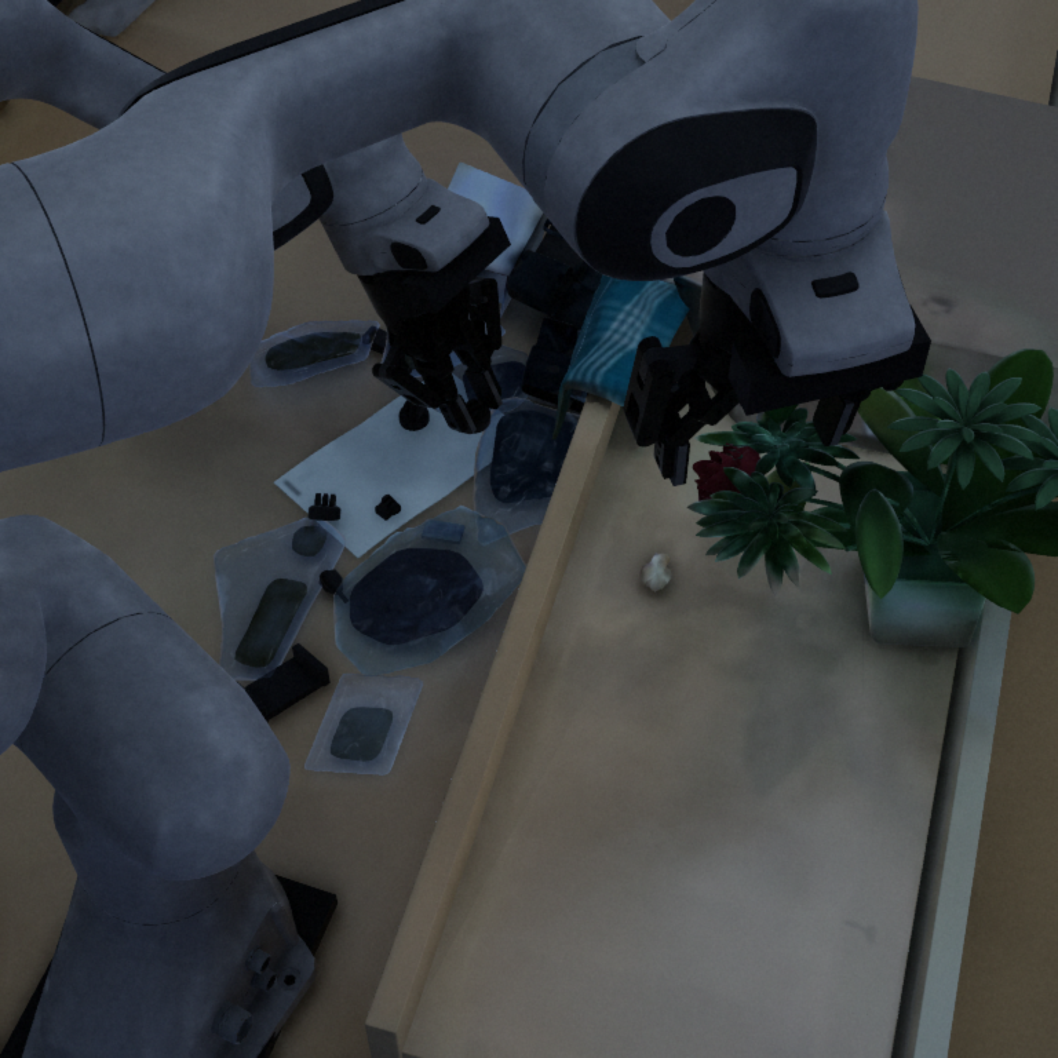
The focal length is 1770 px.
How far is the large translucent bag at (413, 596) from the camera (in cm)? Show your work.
Real span ≈ 16.6 cm
Edges: (341, 651), (506, 527)
Span in pixels = √((506 − 341)² + (651 − 527)²) = 206 px
Depth = focal length × real span / span in pixels = 1770 × 16.6 / 206 = 142.6 cm
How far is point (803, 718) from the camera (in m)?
1.09
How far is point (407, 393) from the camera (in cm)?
141.1
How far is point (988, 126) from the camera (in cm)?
133.3
